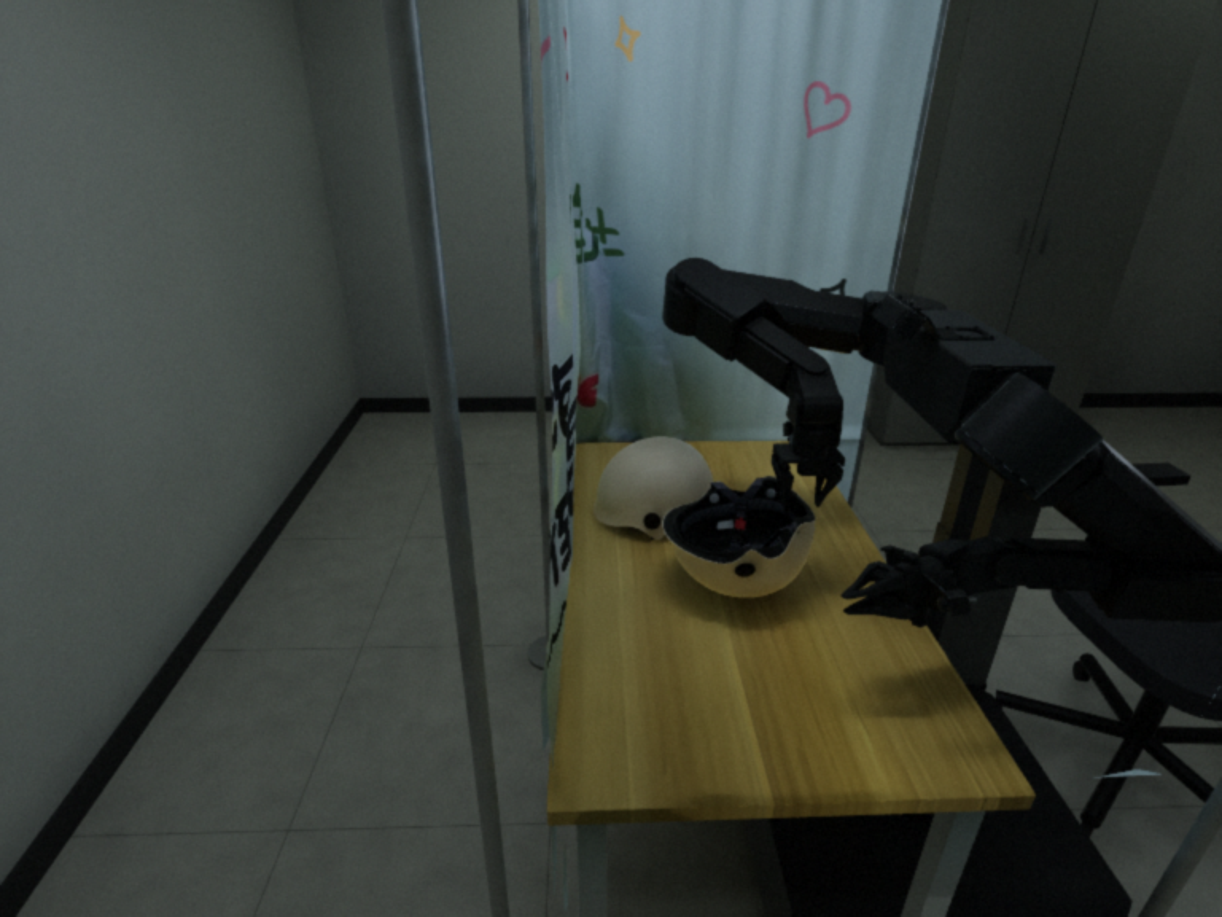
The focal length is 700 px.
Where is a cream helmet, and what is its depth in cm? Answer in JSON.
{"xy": [726, 559], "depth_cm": 110.3}
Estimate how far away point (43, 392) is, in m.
1.543
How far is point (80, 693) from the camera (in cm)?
164.5
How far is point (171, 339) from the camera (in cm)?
201.8
